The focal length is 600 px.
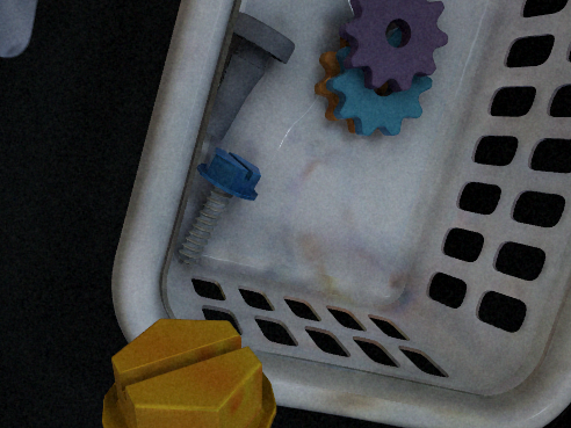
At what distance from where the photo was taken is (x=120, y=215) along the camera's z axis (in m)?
0.303

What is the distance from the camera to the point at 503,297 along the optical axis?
0.385 meters

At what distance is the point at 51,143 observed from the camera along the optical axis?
0.287 meters

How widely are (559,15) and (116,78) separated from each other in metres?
0.214

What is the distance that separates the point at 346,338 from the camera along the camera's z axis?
11.05 inches

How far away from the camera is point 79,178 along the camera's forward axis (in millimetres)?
294

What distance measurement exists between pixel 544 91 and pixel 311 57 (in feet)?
0.366

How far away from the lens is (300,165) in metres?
0.324

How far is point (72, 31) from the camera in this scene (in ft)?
0.934

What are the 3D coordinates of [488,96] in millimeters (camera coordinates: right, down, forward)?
(104, -60, 338)

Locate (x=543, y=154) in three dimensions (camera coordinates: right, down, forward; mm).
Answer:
(149, -33, 379)

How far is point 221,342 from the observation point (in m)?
0.111

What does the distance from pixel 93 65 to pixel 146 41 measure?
0.029 meters
